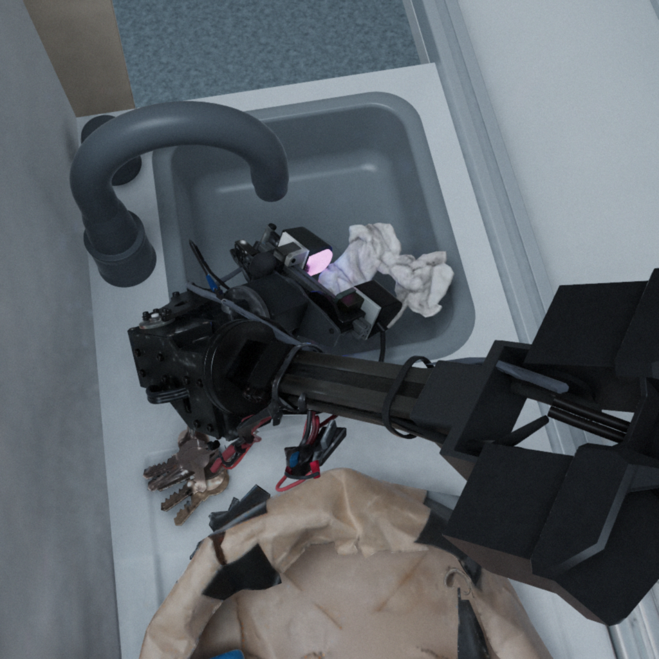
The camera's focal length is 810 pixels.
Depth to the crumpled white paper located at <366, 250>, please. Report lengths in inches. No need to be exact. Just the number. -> 23
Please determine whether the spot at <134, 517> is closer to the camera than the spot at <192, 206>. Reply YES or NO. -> YES
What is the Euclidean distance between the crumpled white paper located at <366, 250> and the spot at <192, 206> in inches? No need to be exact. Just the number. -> 7
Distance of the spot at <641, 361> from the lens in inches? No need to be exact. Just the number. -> 9
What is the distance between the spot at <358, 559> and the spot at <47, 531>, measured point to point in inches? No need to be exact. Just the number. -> 8
